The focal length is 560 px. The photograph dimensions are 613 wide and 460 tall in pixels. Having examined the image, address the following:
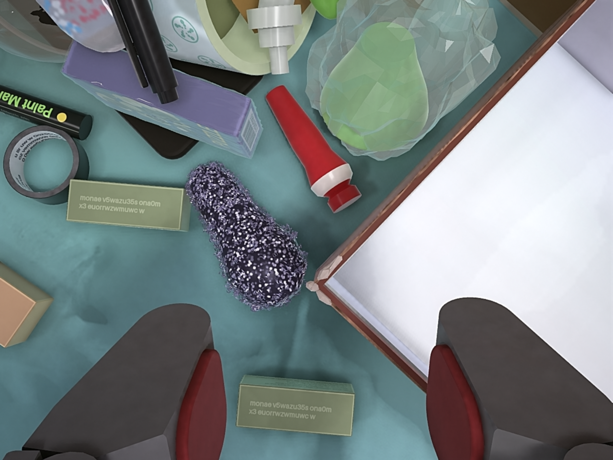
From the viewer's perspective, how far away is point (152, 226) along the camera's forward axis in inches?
10.91

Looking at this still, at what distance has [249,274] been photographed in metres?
0.26

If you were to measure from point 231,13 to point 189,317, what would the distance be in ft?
0.64

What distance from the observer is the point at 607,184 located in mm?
294

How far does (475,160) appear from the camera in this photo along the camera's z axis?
0.967 feet

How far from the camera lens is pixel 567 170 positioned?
29.4 cm

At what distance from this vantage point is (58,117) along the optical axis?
11.22 inches

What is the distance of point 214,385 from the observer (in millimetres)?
136

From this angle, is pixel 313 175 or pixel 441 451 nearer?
pixel 441 451

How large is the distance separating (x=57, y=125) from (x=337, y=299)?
18.4 centimetres

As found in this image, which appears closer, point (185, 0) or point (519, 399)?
point (519, 399)

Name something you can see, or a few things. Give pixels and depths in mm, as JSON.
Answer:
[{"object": "black pen", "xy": [137, 21], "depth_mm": 209}, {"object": "red tube", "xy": [318, 154], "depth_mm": 280}, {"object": "green carton", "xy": [147, 214], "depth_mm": 277}]

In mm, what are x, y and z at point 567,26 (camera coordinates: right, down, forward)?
(92, -71, 195)

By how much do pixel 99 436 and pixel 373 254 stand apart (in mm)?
201

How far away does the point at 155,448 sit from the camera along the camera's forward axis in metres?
0.11

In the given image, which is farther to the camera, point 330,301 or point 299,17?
point 299,17

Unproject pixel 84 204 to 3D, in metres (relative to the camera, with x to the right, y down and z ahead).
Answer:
(-0.111, -0.013, 0.278)
